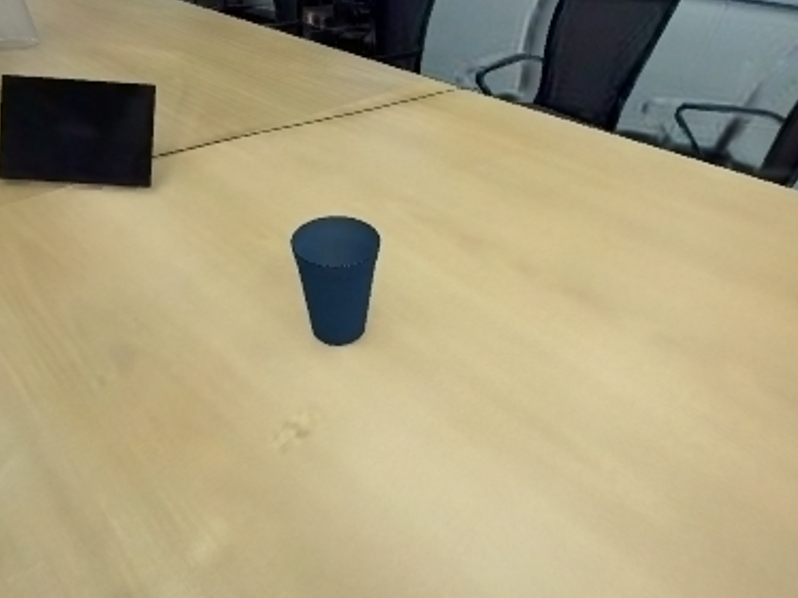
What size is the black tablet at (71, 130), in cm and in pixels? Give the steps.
Physical size ≈ 23.6 cm
Edge pixels: (0, 126), (153, 135)
Size in pixels = √((153 − 0)² + (135 − 126)²) = 153 px
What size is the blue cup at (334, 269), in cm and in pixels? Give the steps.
Physical size ≈ 13.7 cm
Edge pixels: (334, 215), (334, 345)
Size in pixels = 345 − 215 = 130 px
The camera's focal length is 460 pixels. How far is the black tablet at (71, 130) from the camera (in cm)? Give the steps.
Distance from the camera = focal length × physical size ÷ size in pixels = 460 × 23.6 ÷ 153 = 71.0 cm
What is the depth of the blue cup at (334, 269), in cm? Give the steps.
Distance from the camera = focal length × physical size ÷ size in pixels = 460 × 13.7 ÷ 130 = 48.5 cm
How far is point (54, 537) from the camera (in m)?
0.33
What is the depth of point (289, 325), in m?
0.51
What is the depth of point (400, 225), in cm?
68.3
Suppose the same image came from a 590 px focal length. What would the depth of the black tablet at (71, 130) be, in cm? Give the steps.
Distance from the camera = focal length × physical size ÷ size in pixels = 590 × 23.6 ÷ 153 = 91.0 cm
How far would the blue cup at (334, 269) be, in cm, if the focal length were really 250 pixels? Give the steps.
Distance from the camera = focal length × physical size ÷ size in pixels = 250 × 13.7 ÷ 130 = 26.3 cm
